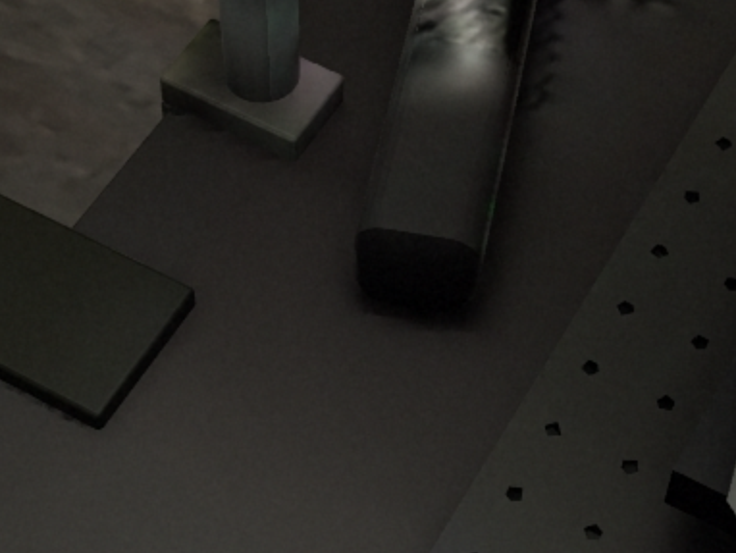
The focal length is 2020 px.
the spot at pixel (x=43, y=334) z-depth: 24.8 inches.
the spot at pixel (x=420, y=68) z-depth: 26.0 inches.
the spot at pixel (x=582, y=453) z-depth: 23.7 inches.
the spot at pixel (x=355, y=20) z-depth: 28.2 inches.
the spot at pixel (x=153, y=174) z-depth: 26.6 inches.
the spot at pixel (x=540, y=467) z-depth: 23.6 inches.
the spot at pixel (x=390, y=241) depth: 24.5 inches.
